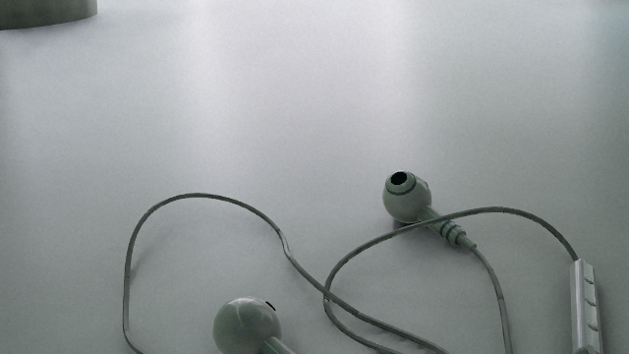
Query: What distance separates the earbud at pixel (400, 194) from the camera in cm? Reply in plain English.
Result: 19.1 centimeters.
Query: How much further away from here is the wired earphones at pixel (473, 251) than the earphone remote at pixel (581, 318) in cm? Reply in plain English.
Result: I'd say 3.7 centimeters.
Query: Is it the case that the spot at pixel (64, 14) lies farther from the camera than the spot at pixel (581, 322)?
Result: Yes.
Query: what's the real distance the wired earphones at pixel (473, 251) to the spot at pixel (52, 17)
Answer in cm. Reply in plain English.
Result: Straight line: 56.4 centimeters.
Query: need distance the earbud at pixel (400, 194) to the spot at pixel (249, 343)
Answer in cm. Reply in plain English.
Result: About 7.5 centimeters, straight-line.
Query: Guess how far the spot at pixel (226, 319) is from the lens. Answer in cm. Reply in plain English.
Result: The camera is 13.4 centimeters from the spot at pixel (226, 319).
